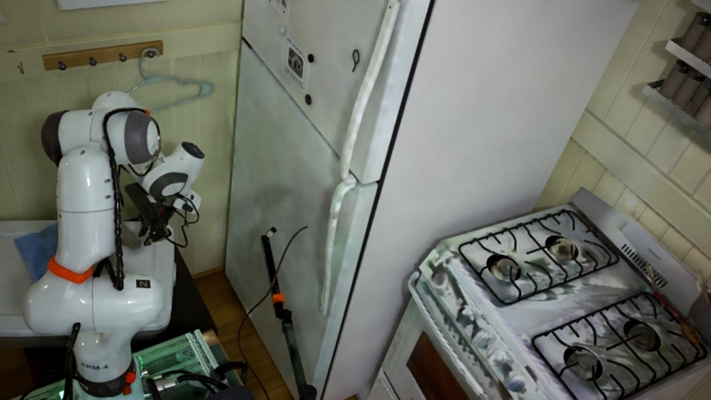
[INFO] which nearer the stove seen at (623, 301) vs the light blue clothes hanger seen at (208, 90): The stove
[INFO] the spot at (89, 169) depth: 117 cm
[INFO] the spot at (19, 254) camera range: 195 cm
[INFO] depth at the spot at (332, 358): 215 cm
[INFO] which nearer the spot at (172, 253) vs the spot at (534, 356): The spot at (534, 356)
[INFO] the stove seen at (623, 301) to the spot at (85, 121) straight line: 145 cm
